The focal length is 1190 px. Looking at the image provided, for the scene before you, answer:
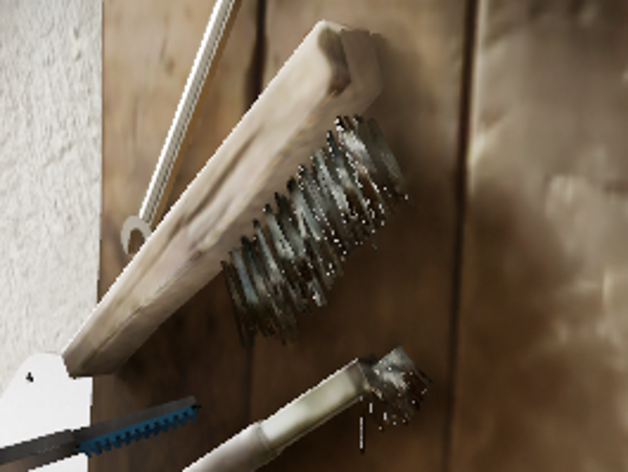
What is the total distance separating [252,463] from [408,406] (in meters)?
0.084

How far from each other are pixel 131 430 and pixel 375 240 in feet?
0.443

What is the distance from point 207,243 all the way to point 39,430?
80.4 cm

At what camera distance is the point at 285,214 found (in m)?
0.446

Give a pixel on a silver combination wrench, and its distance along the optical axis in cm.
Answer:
[164,164], 51.9 cm

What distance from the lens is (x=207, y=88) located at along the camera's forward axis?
503mm

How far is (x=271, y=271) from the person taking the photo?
0.451 meters

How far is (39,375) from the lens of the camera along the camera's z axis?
3.989ft

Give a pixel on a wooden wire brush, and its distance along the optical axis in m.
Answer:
(328, 86), 0.422 m

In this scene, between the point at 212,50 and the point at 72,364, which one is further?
the point at 72,364

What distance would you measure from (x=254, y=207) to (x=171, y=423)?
0.098 metres

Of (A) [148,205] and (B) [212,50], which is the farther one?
(A) [148,205]

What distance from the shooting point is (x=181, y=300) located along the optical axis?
1.698 feet

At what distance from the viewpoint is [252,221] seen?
47.5 cm

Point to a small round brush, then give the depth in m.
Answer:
(340, 390), 0.437 m

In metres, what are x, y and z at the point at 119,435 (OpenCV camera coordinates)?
(-0.078, 0.081, 0.490)

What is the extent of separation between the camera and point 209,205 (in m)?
0.472

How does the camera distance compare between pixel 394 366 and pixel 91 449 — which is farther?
pixel 91 449

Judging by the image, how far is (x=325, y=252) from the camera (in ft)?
1.414

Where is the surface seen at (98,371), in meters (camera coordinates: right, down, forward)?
(-0.097, 0.062, 0.552)
